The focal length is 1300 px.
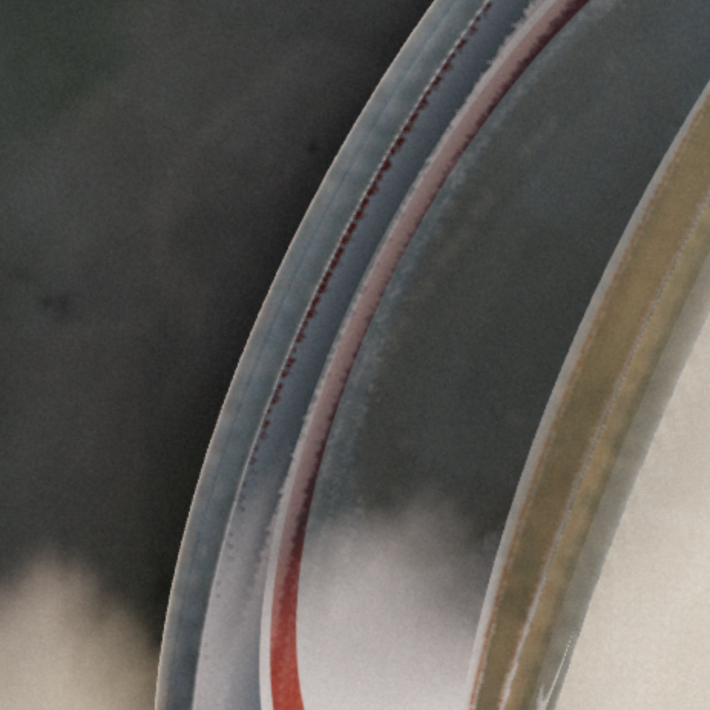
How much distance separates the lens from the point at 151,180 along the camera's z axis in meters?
0.110

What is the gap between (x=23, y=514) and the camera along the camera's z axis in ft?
0.379

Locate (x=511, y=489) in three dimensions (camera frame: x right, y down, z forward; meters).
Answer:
(0.019, 0.016, 0.157)

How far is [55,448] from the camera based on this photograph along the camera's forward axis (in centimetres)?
11.5

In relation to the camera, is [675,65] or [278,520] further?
[675,65]

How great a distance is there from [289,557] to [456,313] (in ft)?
0.100

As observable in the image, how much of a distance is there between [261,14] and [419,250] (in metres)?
0.027

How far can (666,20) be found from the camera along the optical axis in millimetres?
138

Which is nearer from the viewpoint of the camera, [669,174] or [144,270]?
[669,174]

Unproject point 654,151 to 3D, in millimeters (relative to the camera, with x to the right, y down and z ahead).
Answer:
(34, -23, 148)

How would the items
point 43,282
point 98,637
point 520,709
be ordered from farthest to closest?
point 98,637, point 43,282, point 520,709

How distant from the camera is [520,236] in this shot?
0.451 feet

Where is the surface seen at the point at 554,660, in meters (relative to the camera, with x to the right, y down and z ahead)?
(0.011, 0.017, 0.073)

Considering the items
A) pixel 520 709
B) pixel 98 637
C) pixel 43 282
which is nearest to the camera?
pixel 520 709

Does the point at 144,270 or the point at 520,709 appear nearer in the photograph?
the point at 520,709

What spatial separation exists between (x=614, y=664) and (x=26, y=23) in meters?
0.077

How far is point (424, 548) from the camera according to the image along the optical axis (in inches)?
5.90

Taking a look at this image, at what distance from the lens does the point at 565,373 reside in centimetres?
8.4

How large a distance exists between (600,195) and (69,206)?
0.209 ft

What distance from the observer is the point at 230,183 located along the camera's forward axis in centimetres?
11.5

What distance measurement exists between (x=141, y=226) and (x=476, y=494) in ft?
0.194

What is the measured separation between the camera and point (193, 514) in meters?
0.101
